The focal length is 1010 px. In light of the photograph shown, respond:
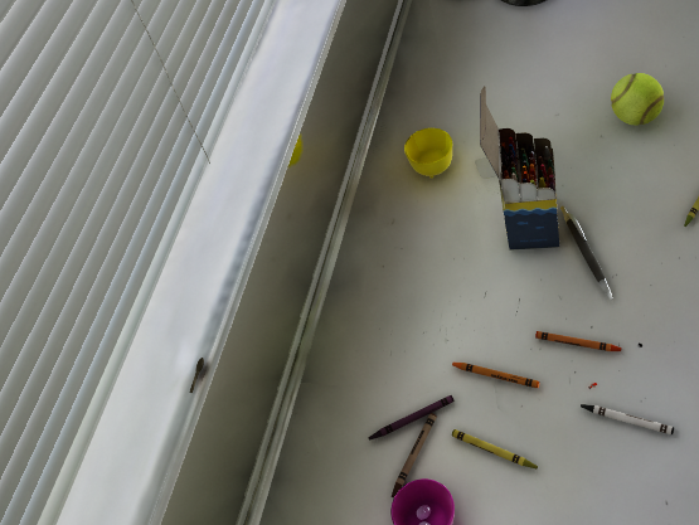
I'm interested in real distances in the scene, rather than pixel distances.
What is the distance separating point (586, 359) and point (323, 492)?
0.963ft

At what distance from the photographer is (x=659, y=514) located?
916 millimetres

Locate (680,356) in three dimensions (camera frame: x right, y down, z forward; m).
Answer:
(0.334, 0.096, 1.002)

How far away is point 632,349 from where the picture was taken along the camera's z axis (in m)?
1.018

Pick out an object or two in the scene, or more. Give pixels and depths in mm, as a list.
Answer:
- yellow cup (437,152): 1222 mm
- pink cup (407,506): 964 mm

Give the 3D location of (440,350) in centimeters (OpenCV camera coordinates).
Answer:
(9.6, 9.2, 106.5)

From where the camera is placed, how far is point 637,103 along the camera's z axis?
3.759 ft

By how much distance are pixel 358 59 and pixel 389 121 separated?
0.096 meters

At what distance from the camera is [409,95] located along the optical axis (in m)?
1.298

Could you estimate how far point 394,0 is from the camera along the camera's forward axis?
1.358m

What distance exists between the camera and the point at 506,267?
110.9 centimetres

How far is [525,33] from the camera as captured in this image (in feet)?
4.347

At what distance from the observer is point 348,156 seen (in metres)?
1.211

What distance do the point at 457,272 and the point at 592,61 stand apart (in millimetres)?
366

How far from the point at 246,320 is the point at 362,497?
0.674ft
